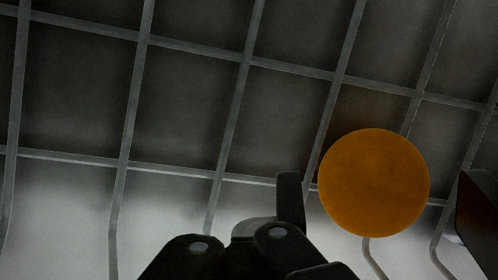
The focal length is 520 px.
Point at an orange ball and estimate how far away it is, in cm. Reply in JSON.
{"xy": [376, 199], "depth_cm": 17.1}
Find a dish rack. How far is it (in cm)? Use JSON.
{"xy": [13, 124], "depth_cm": 16.2}
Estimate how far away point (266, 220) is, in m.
0.139
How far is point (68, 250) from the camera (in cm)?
19.1
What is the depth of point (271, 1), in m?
0.175
